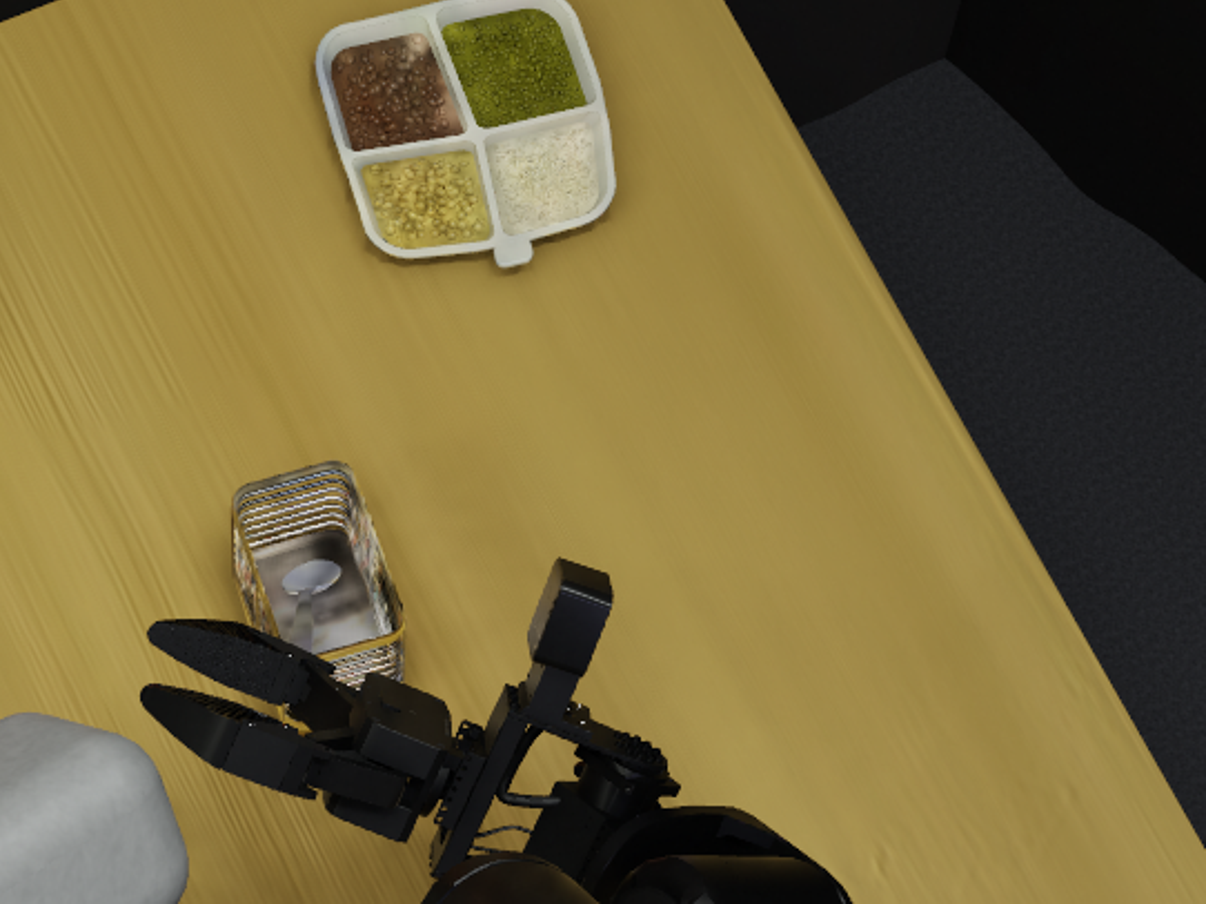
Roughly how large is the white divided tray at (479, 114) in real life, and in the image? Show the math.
Real size ≈ 16.3 cm
Opposite edges: (342, 165), (604, 103)
Size in the image = sqrt((604 - 342)^2 + (165 - 103)^2) = 269 px
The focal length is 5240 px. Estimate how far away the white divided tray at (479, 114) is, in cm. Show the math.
Distance from the camera = focal length * real size / size in the image = 5240 * 16.3 / 269 = 317.5 cm
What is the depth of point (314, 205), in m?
3.125
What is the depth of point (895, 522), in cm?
303.3
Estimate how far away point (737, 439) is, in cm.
305.7
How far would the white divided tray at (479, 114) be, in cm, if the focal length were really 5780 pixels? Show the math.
Distance from the camera = focal length * real size / size in the image = 5780 * 16.3 / 269 = 350.2 cm
